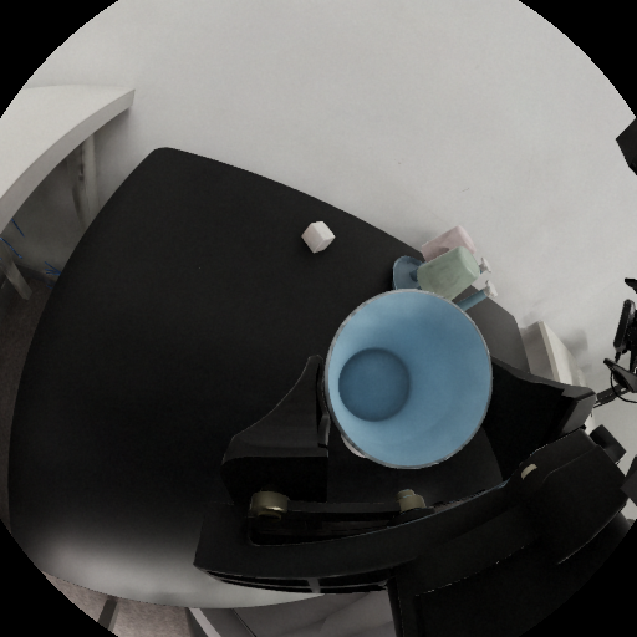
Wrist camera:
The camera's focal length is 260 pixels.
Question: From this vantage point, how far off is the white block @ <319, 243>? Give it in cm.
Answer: approximately 35.4 cm

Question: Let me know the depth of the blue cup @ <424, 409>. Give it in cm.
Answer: approximately 13.9 cm

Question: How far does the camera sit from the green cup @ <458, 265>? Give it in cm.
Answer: approximately 32.4 cm

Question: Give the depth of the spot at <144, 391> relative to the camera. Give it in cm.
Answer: approximately 19.0 cm

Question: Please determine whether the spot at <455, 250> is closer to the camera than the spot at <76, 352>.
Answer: nope

